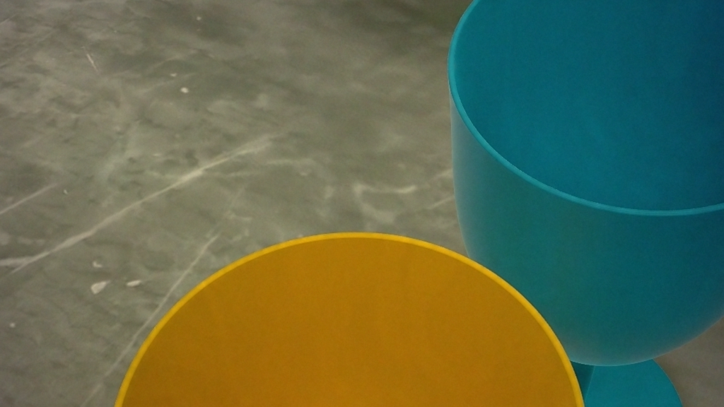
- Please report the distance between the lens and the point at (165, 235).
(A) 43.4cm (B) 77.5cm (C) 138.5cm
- (A)
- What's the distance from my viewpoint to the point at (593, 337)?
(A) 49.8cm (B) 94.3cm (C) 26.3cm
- (C)
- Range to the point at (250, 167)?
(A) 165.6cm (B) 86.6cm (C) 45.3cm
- (C)
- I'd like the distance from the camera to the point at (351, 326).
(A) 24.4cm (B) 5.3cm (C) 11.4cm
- (A)
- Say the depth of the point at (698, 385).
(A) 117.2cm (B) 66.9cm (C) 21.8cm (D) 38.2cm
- (D)
